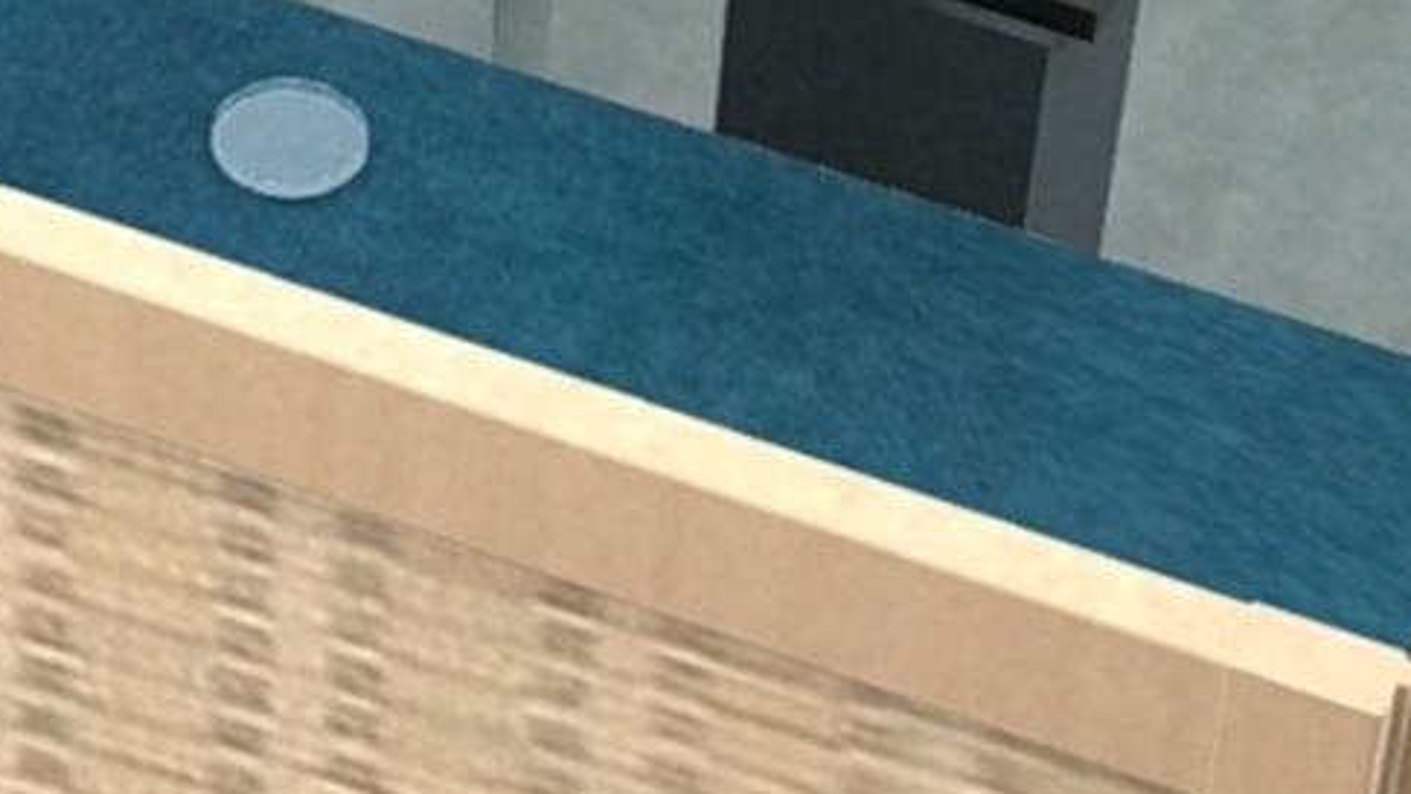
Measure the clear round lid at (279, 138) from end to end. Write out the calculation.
Physical size ≈ 6.1 cm
Opposite edges: (212, 138), (366, 138)
Apparent size = 366 - 212 = 154 px
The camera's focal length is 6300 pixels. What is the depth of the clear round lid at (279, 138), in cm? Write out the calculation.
Distance from the camera = focal length × physical size / apparent size = 6300 × 6.1 / 154 = 249.5 cm
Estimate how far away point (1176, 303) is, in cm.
245.2
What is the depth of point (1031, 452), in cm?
238.9
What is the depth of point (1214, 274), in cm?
354.2
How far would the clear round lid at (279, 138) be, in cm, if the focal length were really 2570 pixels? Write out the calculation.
Distance from the camera = focal length × physical size / apparent size = 2570 × 6.1 / 154 = 101.8 cm
